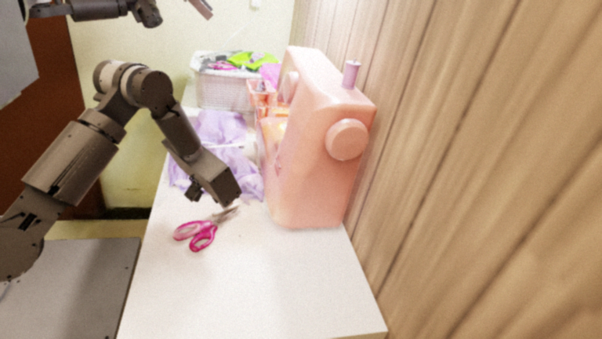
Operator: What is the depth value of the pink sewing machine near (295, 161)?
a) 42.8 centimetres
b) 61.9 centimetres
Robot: b)
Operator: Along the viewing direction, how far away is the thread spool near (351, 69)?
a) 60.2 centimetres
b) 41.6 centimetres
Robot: a)
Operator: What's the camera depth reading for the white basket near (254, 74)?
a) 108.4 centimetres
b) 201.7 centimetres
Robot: a)
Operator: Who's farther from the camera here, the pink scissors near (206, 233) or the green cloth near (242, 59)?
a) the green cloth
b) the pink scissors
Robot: a)
